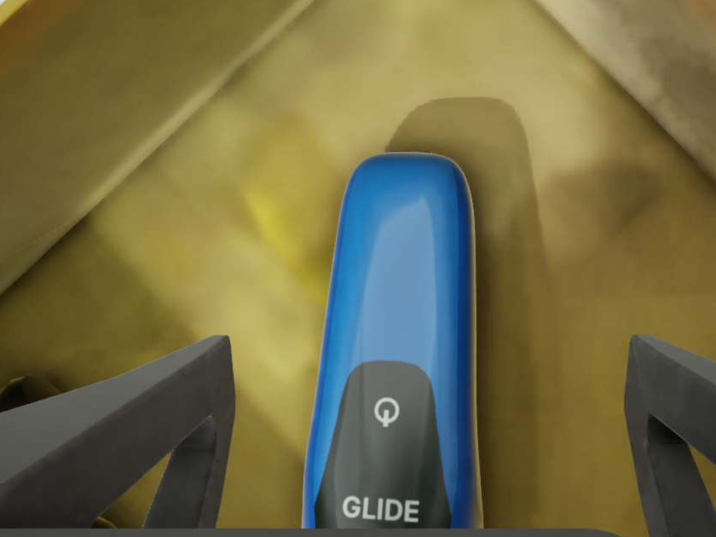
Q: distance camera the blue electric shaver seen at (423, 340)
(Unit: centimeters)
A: The distance between the lens and the blue electric shaver seen at (423, 340) is 25.1 centimetres.
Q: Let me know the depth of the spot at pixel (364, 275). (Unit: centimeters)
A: The depth at the spot at pixel (364, 275) is 25.8 centimetres.
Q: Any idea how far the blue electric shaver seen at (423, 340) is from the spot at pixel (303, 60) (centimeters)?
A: The segment joining the blue electric shaver seen at (423, 340) and the spot at pixel (303, 60) has a length of 10.2 centimetres.
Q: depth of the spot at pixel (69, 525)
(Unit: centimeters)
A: The picture puts the spot at pixel (69, 525) at a depth of 9.1 centimetres.
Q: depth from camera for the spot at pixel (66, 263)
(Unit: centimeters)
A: From where the picture was taken, the spot at pixel (66, 263) is about 30.5 centimetres away.
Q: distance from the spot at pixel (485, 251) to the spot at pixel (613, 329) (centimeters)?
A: The distance separating the spot at pixel (485, 251) and the spot at pixel (613, 329) is roughly 4.5 centimetres.
